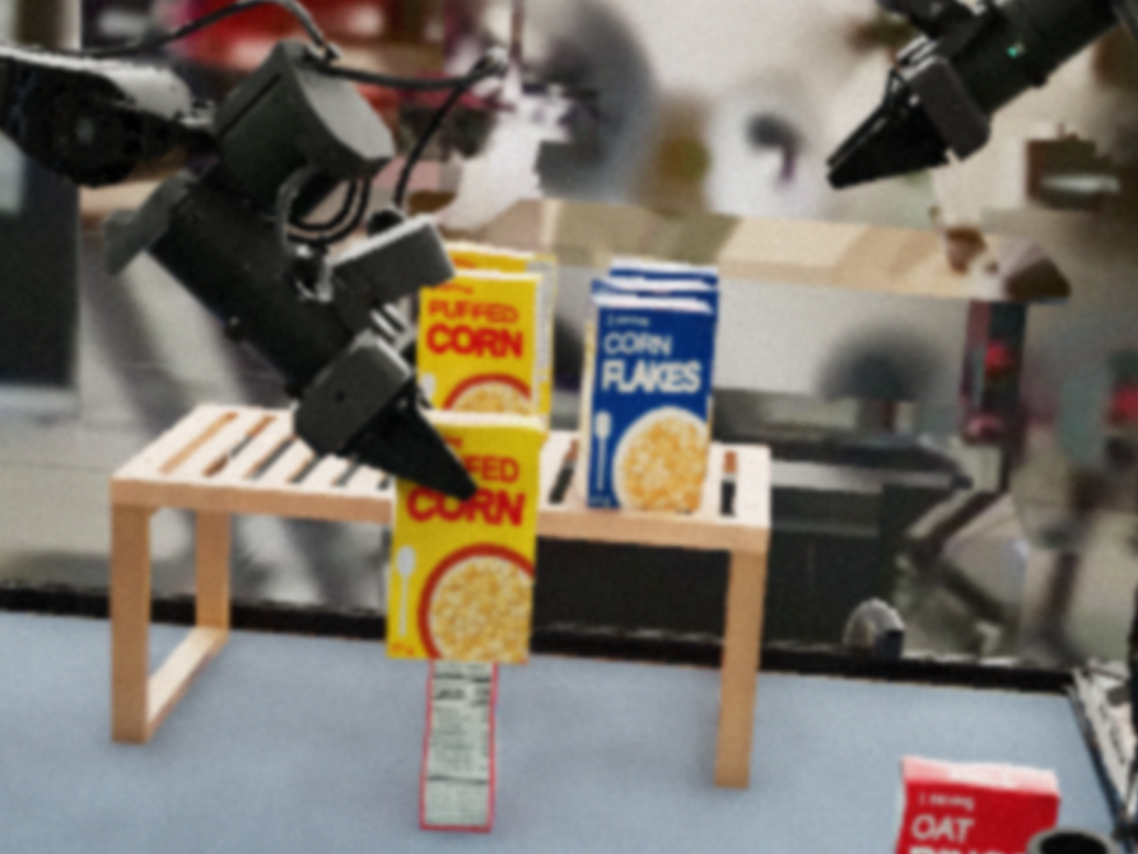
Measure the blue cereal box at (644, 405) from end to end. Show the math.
True span ≈ 12.9 cm
Edges: (638, 510), (651, 297)
Span in pixels = sqrt((651 - 638)^2 + (510 - 297)^2) = 213 px
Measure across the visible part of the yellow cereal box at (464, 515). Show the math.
True span ≈ 13.1 cm
Edges: (456, 660), (470, 413)
Span in pixels = sqrt((470 - 456)^2 + (660 - 413)^2) = 247 px
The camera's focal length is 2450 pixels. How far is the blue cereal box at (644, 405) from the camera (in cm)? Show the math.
Depth = focal length * true span / span in pixels = 2450 * 12.9 / 213 = 148.4 cm
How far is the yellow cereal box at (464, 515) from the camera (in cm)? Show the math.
Depth = focal length * true span / span in pixels = 2450 * 13.1 / 247 = 129.9 cm
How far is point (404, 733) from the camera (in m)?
1.591
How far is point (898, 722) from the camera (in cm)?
169.7
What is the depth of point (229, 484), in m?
1.482
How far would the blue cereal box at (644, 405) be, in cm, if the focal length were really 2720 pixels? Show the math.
Depth = focal length * true span / span in pixels = 2720 * 12.9 / 213 = 164.7 cm
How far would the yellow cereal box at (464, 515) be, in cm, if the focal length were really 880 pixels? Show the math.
Depth = focal length * true span / span in pixels = 880 * 13.1 / 247 = 46.7 cm
